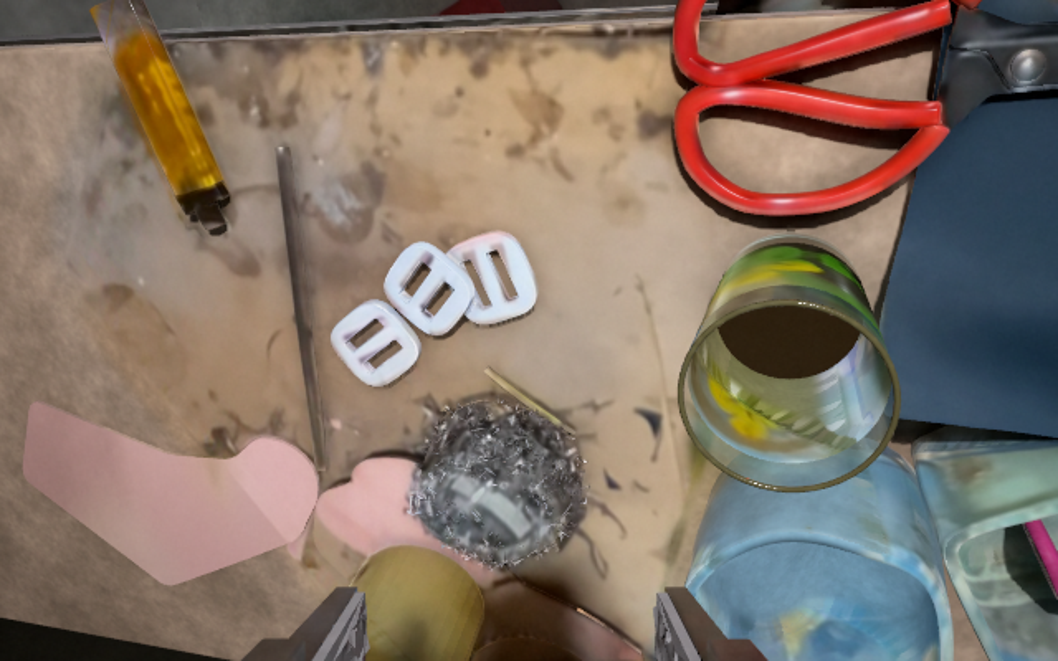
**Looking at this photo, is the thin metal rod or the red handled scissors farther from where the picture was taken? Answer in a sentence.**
Between the red handled scissors and the thin metal rod, the one that lies farther from the camera is the thin metal rod.

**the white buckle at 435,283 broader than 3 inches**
no

